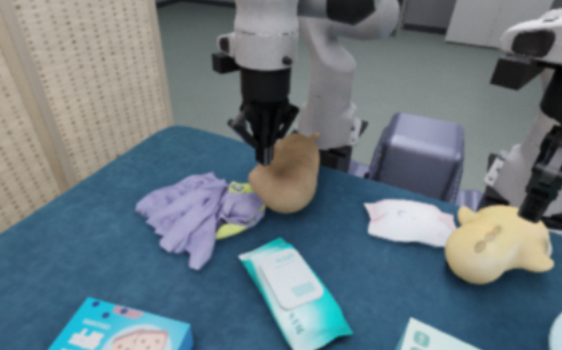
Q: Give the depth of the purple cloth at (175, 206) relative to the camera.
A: 701 millimetres
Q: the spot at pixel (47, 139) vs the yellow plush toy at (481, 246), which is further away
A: The spot at pixel (47, 139)
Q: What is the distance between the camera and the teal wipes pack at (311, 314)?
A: 525 millimetres
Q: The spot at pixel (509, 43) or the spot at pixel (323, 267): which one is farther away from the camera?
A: The spot at pixel (323, 267)
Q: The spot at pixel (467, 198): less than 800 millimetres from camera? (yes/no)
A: No
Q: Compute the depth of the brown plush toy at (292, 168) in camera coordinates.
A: 686 millimetres
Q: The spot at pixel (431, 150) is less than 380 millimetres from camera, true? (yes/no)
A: No
